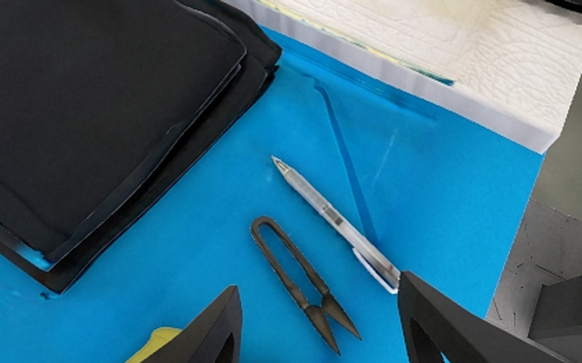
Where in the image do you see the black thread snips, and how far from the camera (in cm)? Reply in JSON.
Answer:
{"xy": [315, 317], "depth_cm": 21.5}

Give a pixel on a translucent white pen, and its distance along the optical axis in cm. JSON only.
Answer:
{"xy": [345, 230], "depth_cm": 23.7}

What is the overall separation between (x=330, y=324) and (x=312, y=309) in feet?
0.051

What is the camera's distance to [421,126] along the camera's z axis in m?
0.290

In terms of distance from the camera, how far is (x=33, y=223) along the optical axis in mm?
216

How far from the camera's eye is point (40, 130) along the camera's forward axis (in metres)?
0.249

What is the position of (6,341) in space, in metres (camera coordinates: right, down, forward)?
(-0.174, 0.099, 0.217)

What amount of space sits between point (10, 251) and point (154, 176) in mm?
102

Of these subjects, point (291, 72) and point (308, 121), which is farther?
point (291, 72)

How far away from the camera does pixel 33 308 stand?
0.744ft

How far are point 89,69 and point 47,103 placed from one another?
0.036 m

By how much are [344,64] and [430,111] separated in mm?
86

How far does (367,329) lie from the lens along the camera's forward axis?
0.216 metres

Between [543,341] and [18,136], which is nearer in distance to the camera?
[18,136]

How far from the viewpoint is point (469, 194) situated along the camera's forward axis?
260 millimetres

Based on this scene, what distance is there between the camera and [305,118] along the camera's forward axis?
0.296m

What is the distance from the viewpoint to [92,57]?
27.0cm

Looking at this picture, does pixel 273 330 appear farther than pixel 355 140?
No

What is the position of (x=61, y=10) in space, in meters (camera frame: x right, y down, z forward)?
(-0.170, -0.126, 0.285)
